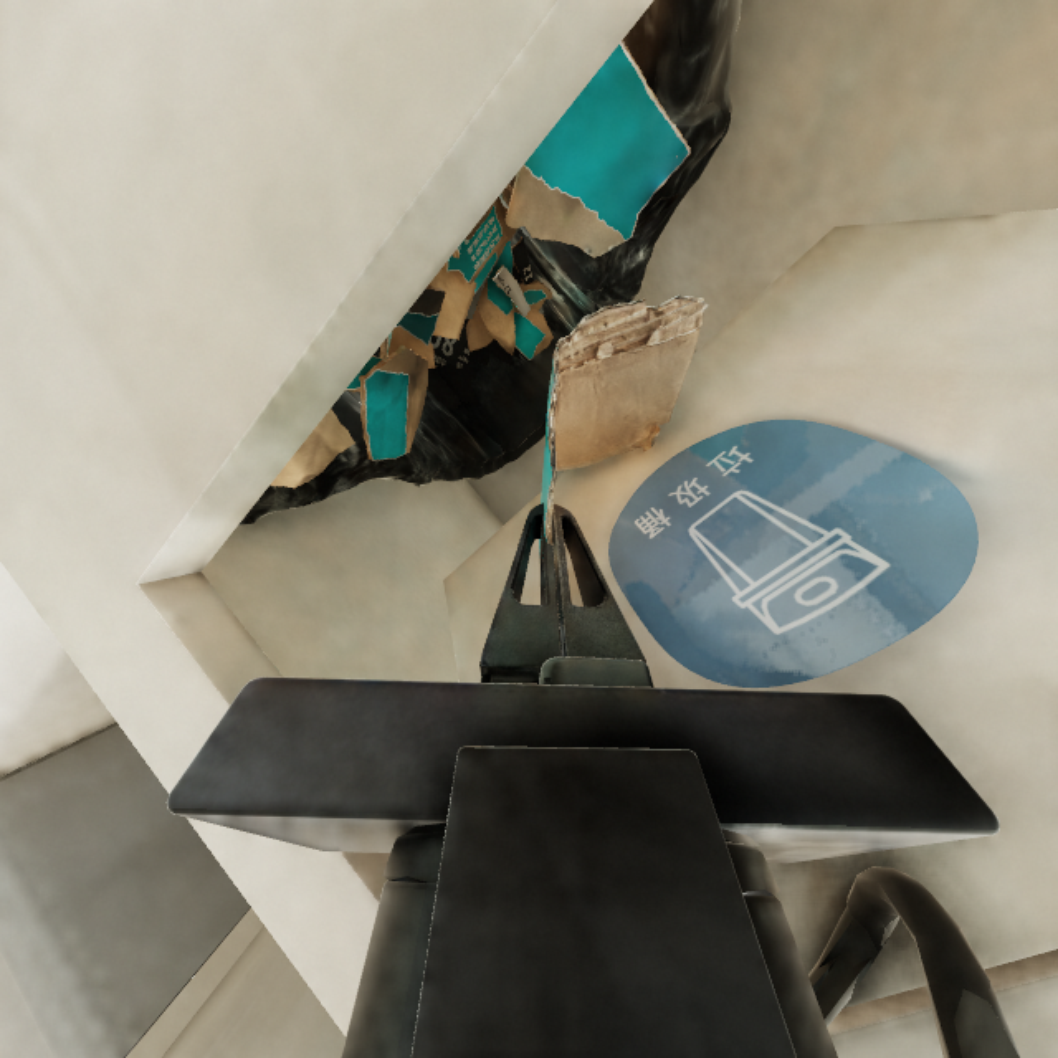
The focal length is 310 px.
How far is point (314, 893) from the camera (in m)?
0.099
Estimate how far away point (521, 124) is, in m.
0.070
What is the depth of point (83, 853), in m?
0.336
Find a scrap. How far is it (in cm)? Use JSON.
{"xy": [405, 382], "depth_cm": 19.0}
